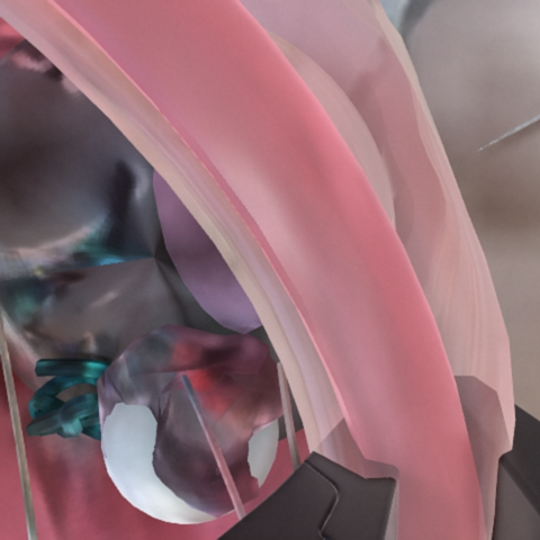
In the gripper's camera frame, the direction toward the glossy ball seen at <134, 437> is down.
With respect to the gripper tips, the lateral displacement of the glossy ball seen at <134, 437> is 8 cm left.
The forward offset of the glossy ball seen at <134, 437> from the gripper's fingertips along the gripper's pointing direction is 7 cm.
